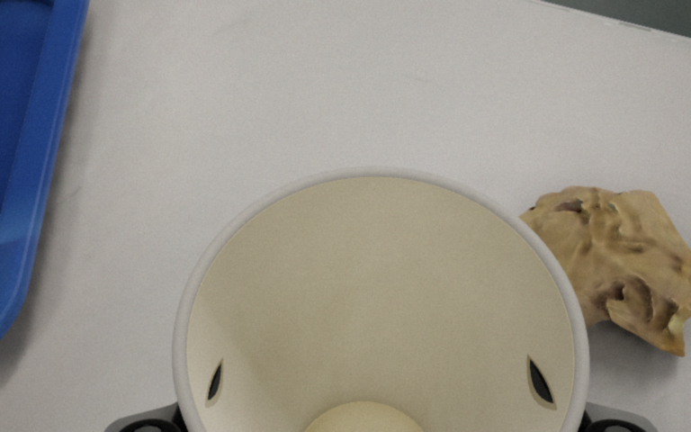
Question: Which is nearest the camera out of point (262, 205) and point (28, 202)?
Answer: point (262, 205)

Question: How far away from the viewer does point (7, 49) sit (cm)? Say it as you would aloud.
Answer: forty-four centimetres

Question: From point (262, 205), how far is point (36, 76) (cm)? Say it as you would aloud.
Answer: twenty-eight centimetres

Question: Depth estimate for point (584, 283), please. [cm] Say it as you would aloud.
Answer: thirty-one centimetres

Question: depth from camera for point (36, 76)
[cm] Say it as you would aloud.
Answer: thirty-eight centimetres

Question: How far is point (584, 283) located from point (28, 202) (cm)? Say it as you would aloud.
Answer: twenty-five centimetres

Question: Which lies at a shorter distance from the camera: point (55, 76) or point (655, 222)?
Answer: point (655, 222)

